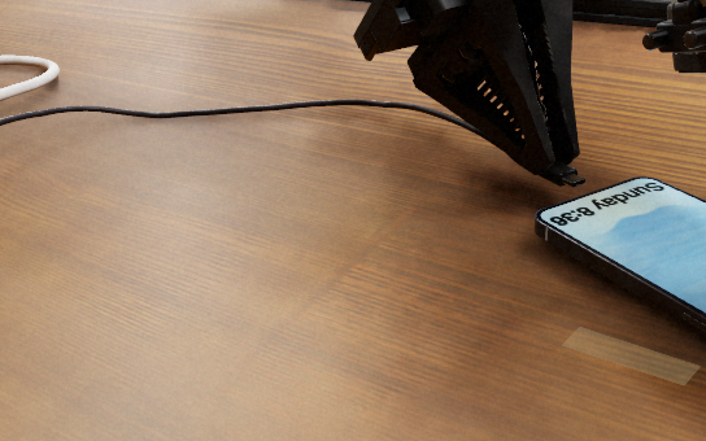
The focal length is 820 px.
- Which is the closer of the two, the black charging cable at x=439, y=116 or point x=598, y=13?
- the black charging cable at x=439, y=116
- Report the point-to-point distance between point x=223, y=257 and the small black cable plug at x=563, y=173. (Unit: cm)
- 15.5 cm
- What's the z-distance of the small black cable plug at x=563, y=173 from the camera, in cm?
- 36.3 cm
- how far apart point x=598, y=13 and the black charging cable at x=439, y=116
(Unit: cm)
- 23.2 cm
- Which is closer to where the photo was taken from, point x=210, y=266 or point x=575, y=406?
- point x=575, y=406
